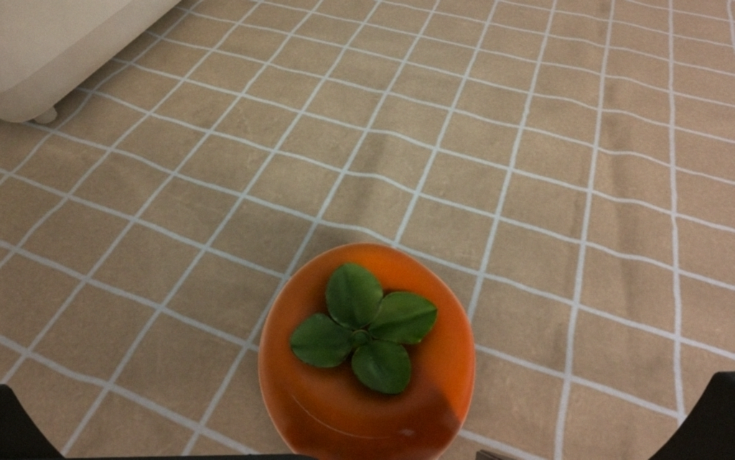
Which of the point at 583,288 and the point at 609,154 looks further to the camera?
the point at 609,154

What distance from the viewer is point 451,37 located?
0.345 metres

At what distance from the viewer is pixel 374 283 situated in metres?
0.158

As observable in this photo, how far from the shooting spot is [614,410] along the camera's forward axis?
18.5 cm

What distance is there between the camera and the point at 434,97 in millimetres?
302

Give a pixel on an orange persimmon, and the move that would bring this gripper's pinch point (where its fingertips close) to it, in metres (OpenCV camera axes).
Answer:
(365, 351), offset (0.000, -0.038, 0.002)

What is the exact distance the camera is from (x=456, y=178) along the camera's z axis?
0.857 feet

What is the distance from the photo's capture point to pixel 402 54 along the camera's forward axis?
0.330 m

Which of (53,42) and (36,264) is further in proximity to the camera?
(53,42)

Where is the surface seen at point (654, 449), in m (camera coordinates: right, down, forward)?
(0.118, 0.091, 0.177)

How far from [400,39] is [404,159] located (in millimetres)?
130

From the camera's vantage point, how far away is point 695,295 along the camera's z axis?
8.57 inches

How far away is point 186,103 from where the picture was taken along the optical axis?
29.8cm

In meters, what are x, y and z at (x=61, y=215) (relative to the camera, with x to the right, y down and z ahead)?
(-0.174, -0.008, 0.244)

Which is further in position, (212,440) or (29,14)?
(29,14)

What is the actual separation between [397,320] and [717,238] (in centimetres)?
20.2

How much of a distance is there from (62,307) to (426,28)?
12.52 inches

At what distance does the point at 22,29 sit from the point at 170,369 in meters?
0.205
